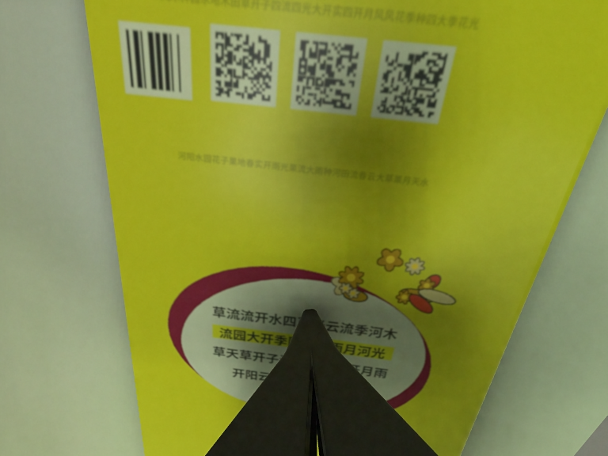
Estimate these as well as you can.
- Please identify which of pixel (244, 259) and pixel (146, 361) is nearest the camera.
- Pixel (244, 259) is closer.
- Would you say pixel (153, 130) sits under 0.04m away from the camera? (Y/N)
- N
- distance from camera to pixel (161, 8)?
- Pixel (161, 8) sits about 0.085m away.
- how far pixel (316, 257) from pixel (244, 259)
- roughly 0.028m
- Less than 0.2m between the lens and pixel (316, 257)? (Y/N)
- Y
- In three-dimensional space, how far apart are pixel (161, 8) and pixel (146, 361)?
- I'd say 0.139m.
